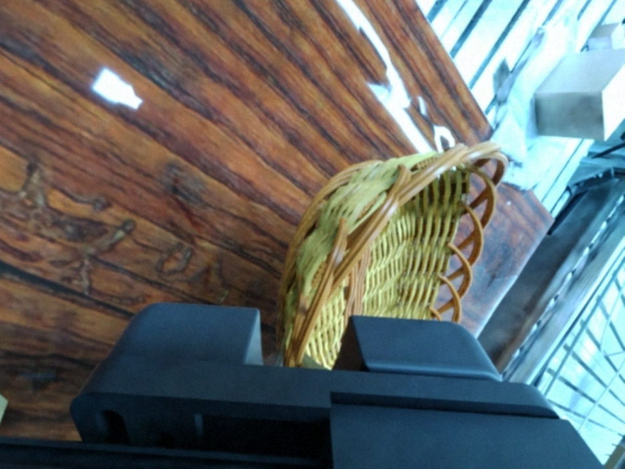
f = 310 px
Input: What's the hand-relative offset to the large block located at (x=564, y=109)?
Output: 10.6 in to the right, 3.6 in up, 9.0 in forward.
